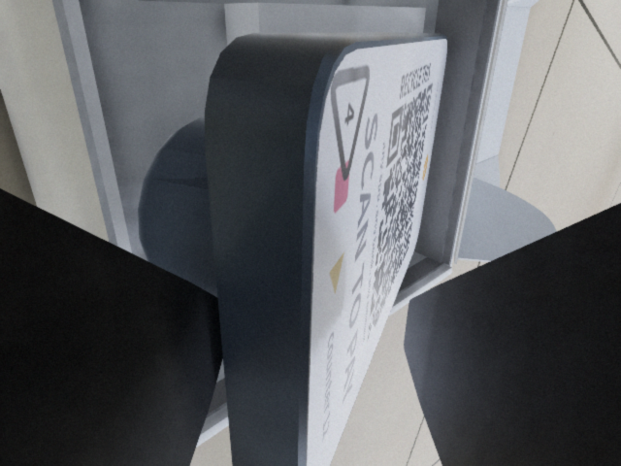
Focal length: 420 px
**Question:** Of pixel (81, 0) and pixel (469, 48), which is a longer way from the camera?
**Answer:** pixel (469, 48)

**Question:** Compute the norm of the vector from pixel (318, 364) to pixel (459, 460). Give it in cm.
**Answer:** 2.7

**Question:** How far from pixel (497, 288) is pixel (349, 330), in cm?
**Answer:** 5.4

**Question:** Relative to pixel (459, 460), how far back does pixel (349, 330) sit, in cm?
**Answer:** 4.0

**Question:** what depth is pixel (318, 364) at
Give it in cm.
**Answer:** 7.4

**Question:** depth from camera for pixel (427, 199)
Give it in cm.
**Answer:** 20.1

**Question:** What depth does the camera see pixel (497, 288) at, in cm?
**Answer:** 4.3

